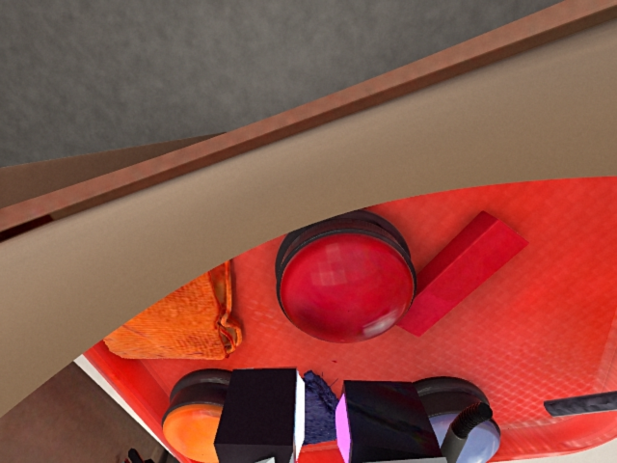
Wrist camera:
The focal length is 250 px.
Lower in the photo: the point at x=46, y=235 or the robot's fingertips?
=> In the photo, the robot's fingertips appear lower than the point at x=46, y=235.
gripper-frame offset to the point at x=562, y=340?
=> It's 177 mm to the right, 42 mm down and 62 mm forward.
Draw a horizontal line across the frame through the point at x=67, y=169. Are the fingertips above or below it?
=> The fingertips appear below the point at x=67, y=169 in the frame.
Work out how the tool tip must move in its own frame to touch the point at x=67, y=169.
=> In the end effector's own frame, reaching the point at x=67, y=169 takes a move of 273 mm to the left, 56 mm up and 210 mm forward.
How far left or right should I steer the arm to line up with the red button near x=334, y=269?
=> Estimate: 7 mm to the right.
